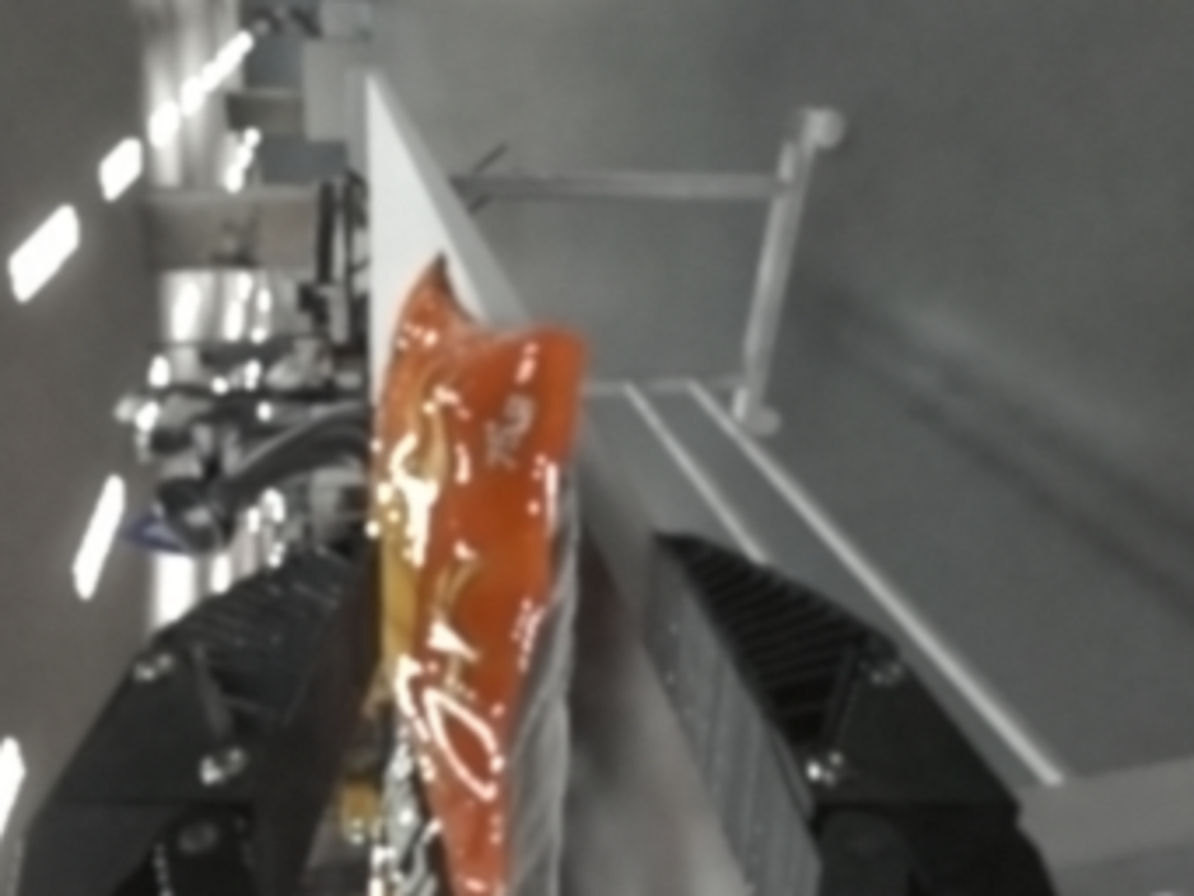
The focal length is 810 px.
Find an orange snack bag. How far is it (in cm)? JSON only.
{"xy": [498, 495], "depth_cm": 16.9}
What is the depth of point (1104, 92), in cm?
82.6
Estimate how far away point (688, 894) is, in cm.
16.9
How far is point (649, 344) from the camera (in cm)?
203.6
